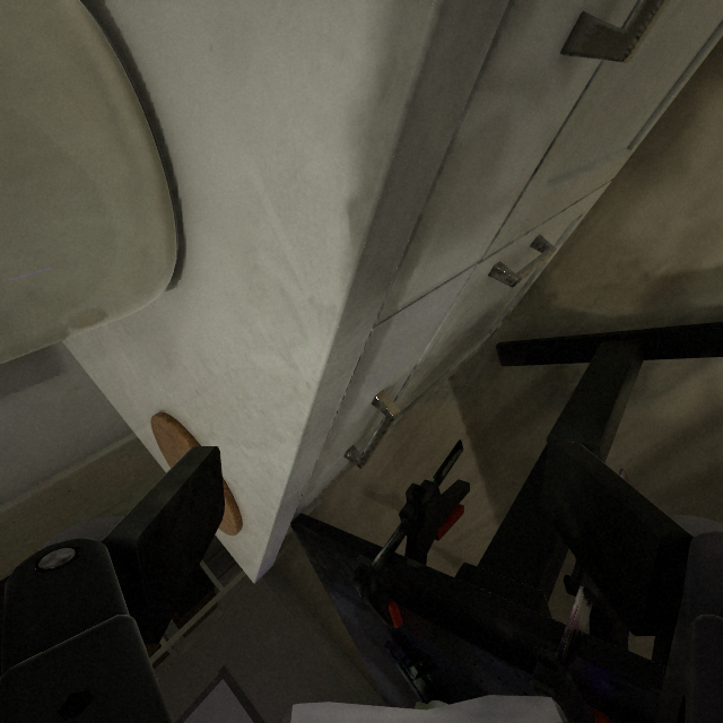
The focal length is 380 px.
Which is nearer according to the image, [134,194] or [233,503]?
[134,194]

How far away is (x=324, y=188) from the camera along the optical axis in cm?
14.1

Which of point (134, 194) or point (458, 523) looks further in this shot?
point (458, 523)

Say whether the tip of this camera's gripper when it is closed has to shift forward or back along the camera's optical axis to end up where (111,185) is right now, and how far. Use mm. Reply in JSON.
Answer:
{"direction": "forward", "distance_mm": 63}

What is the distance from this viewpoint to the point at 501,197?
28.0cm

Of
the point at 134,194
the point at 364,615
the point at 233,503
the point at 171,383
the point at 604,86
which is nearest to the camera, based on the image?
the point at 134,194

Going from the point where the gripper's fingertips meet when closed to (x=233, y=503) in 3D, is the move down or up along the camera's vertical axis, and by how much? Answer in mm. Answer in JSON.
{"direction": "down", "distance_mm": 132}

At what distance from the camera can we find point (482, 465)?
4.875 feet

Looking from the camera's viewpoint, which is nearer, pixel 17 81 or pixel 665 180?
pixel 17 81

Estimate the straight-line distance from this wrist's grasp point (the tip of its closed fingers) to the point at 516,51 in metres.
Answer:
0.179

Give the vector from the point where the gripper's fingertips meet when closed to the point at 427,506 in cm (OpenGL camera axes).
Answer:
(7.6, -15.1, -35.4)

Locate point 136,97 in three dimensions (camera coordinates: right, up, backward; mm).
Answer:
(-111, 130, -186)

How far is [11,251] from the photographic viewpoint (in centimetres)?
16.0

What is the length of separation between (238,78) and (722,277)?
40.53 inches

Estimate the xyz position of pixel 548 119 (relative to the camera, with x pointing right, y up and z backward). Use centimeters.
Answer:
(12.1, 15.7, -24.5)

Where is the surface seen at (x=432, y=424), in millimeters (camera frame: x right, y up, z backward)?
(293, -260, -1568)

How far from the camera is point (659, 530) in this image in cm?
6.4

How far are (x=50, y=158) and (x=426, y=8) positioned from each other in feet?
0.525

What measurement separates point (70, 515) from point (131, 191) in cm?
143.2

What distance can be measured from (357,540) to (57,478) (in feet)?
3.379

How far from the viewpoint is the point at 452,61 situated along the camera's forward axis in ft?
0.364

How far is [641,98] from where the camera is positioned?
0.466 meters

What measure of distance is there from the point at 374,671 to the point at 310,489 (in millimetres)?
402

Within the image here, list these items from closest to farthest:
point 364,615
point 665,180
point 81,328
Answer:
point 81,328 < point 364,615 < point 665,180

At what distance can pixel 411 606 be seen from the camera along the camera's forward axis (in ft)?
1.387

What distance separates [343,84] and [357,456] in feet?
1.492

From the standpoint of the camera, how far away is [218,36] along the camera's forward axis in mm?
142
